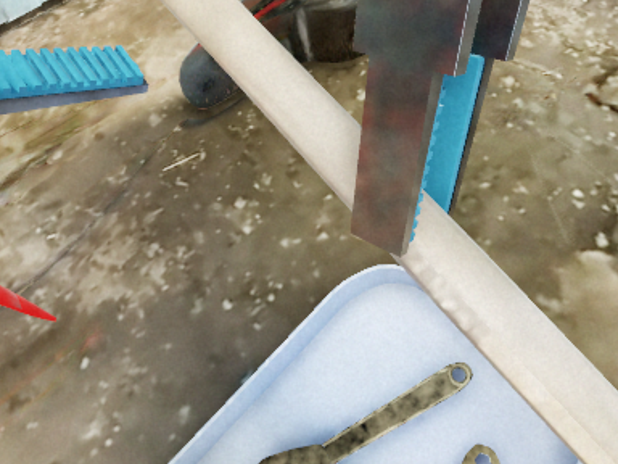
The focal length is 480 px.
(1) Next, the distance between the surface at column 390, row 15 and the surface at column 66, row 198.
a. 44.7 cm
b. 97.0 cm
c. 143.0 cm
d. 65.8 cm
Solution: a. 44.7 cm
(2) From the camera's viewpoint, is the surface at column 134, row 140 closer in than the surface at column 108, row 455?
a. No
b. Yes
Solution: a. No
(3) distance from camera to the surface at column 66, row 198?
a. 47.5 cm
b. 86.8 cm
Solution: a. 47.5 cm
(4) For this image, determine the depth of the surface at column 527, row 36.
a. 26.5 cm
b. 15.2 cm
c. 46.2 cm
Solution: c. 46.2 cm
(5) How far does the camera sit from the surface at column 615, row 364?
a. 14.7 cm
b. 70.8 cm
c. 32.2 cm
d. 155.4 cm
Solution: c. 32.2 cm
